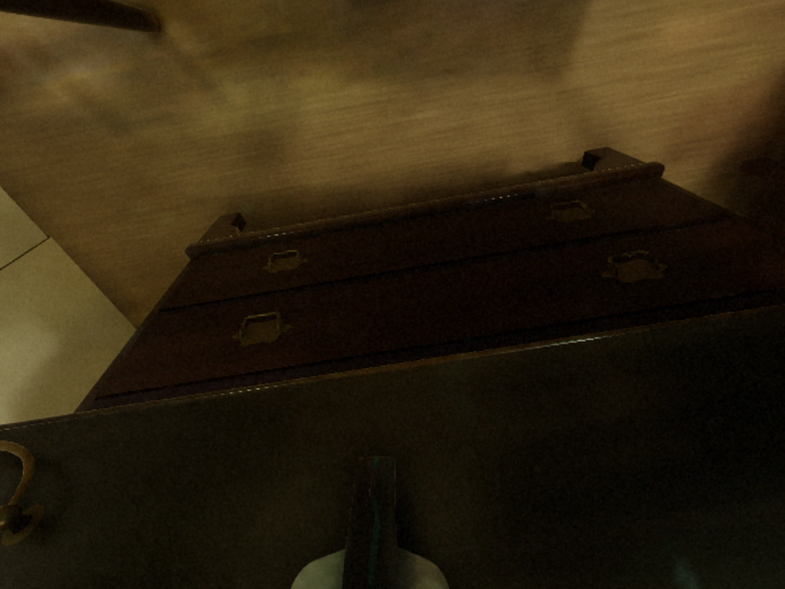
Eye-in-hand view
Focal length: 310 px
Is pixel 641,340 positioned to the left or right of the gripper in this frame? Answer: Relative to the end effector, pixel 641,340 falls on the right.
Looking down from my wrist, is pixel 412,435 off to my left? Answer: No
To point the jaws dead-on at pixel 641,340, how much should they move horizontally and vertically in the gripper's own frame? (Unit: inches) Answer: To line the gripper up with pixel 641,340 in its own frame, it should move 5 inches right and 1 inch up.
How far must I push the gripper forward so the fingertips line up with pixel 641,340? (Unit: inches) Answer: In the pointing direction, the distance still to close between the jaws and pixel 641,340 is 2 inches.
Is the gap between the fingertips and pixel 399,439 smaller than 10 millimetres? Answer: No
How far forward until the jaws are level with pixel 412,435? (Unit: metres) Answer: Pixel 412,435 lies ahead of the gripper tips, along the gripper axis, by 0.02 metres.
